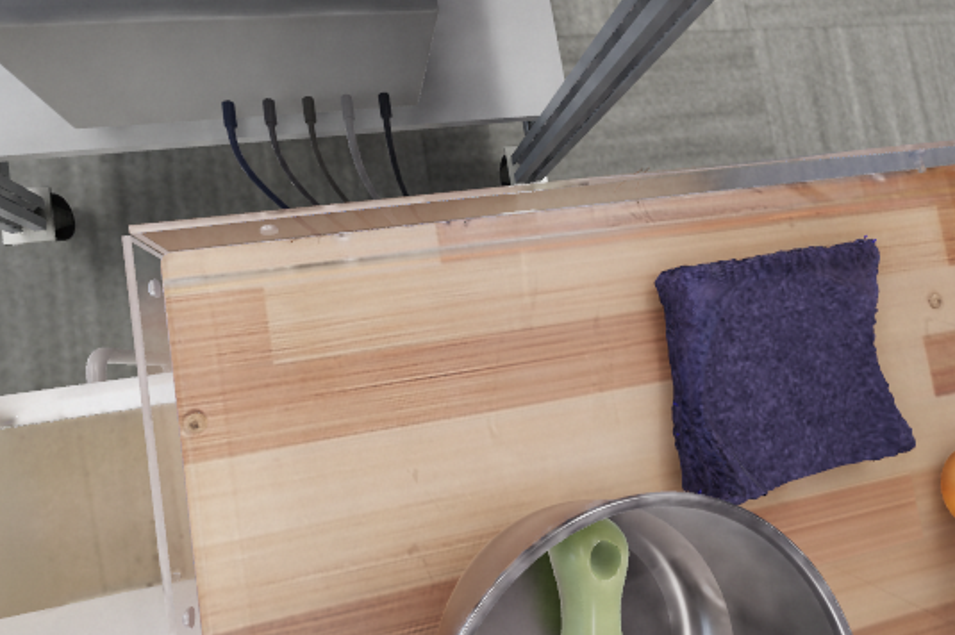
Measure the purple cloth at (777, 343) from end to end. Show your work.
Real span ≈ 9.1 cm
Opposite edges: (762, 255), (801, 477)
Span in pixels = √((801 − 762)² + (477 − 255)²) = 225 px
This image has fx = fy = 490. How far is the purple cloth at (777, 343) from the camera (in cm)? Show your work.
Distance from the camera = focal length × real span ÷ span in pixels = 490 × 9.1 ÷ 225 = 19.8 cm
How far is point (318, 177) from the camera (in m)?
0.718
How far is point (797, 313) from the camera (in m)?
0.205
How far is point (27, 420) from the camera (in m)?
0.239
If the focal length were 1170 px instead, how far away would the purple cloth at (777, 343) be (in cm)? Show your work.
Distance from the camera = focal length × real span ÷ span in pixels = 1170 × 9.1 ÷ 225 = 47.3 cm
